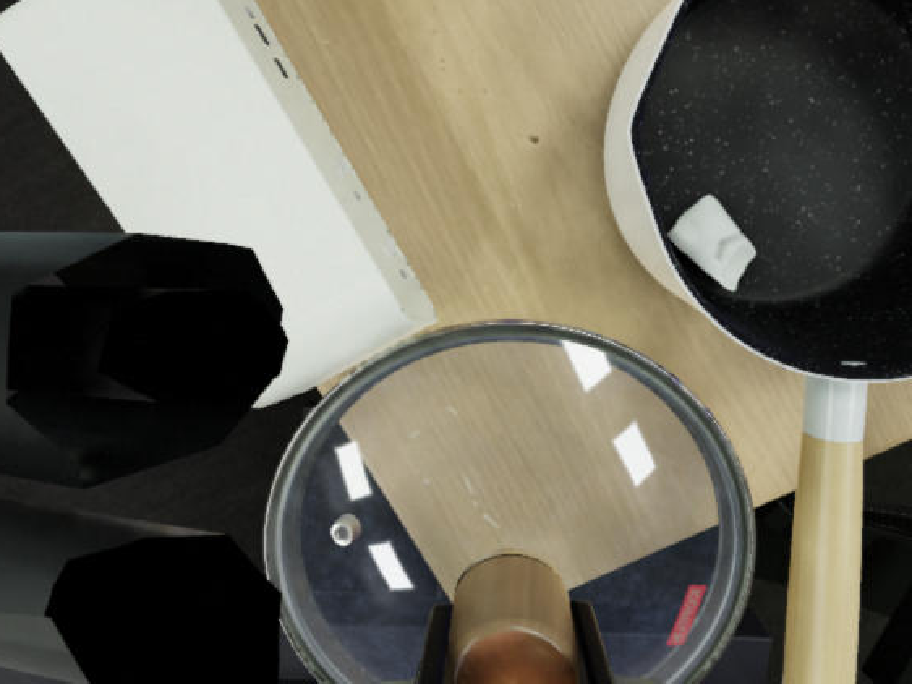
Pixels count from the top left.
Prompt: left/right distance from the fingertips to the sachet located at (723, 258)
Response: Right 3.9 inches

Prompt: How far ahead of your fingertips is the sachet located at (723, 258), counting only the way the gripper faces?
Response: 3.2 inches

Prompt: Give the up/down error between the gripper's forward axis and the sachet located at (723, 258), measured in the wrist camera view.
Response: Up 4.6 inches

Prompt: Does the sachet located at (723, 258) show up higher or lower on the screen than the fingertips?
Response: Higher

